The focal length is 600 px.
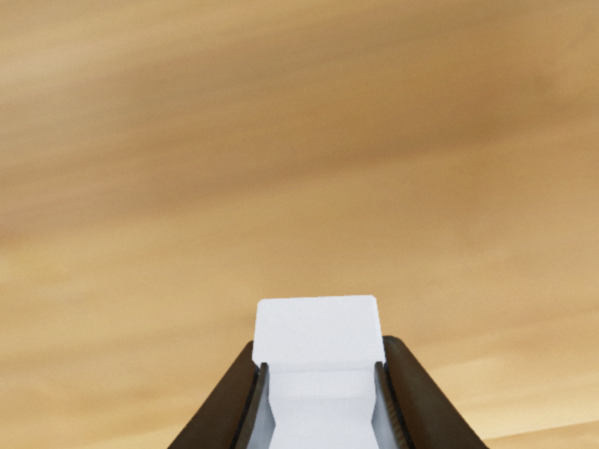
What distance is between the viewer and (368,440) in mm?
90

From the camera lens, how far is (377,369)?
0.09 metres

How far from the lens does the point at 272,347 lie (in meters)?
0.09

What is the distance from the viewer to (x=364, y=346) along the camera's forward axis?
0.09m

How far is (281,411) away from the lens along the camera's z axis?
0.09 metres

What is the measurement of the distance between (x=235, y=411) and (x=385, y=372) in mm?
23

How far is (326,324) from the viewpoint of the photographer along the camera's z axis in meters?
0.10

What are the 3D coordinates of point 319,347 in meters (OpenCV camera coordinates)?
(0.003, 0.019, 0.091)

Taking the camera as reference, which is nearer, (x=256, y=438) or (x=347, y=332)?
(x=256, y=438)

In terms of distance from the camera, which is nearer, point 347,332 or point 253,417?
point 253,417

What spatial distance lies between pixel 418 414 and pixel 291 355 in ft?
0.08

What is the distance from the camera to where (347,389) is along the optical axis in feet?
0.28

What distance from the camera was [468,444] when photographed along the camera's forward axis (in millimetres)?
65

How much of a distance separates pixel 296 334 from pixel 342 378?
11 millimetres

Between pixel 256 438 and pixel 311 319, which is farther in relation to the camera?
pixel 311 319

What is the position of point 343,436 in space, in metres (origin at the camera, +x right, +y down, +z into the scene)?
(0.007, 0.032, 0.089)
